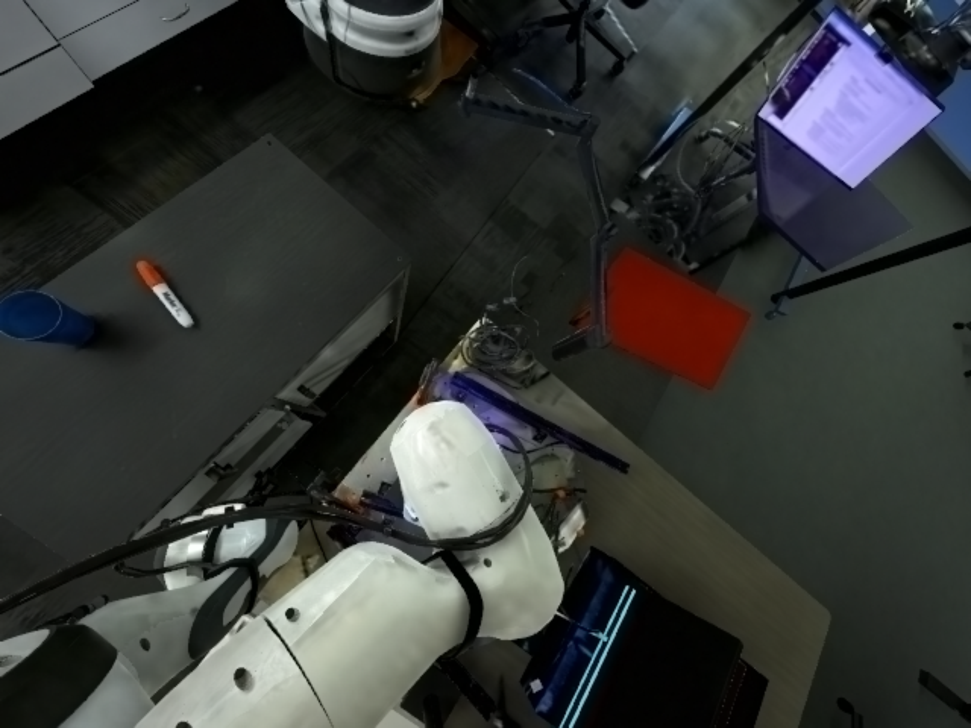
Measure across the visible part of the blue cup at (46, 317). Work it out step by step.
Actual size ≈ 7.7 cm
Edges: (44, 342), (49, 294)
Apparent size = √((49 - 44)² + (342 - 294)²) = 48 px
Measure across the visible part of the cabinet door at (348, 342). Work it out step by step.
Actual size ≈ 37.4 cm
Edges: (290, 401), (402, 290)
Apparent size = √((402 - 290)² + (401 - 290)²) = 158 px
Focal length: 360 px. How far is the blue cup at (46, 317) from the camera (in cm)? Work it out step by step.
Distance = focal length × actual size / apparent size = 360 × 7.7 / 48 = 57.8 cm
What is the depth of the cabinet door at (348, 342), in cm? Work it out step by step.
Distance = focal length × actual size / apparent size = 360 × 37.4 / 158 = 85.2 cm
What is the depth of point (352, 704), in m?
0.219
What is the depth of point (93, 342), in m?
0.601
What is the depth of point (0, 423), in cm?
55.1
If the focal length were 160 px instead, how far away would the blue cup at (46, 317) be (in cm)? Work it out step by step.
Distance = focal length × actual size / apparent size = 160 × 7.7 / 48 = 25.7 cm
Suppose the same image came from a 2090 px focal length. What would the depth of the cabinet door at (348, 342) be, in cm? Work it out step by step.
Distance = focal length × actual size / apparent size = 2090 × 37.4 / 158 = 494.7 cm
